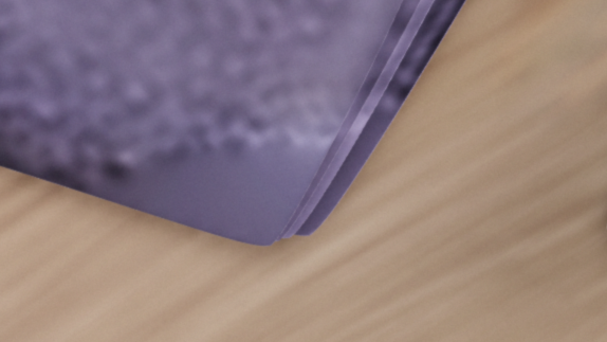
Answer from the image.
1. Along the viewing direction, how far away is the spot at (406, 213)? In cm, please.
Approx. 19.2 centimeters
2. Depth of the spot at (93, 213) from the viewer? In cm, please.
Approx. 18.6 centimeters
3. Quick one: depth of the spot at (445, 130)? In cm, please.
Approx. 18.7 centimeters
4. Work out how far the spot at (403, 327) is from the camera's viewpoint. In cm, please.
Approx. 20.1 centimeters
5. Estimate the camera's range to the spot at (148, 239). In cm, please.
Approx. 18.9 centimeters
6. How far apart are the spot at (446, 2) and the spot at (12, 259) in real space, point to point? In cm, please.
Approx. 7.6 centimeters
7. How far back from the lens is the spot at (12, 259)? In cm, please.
Approx. 18.8 centimeters
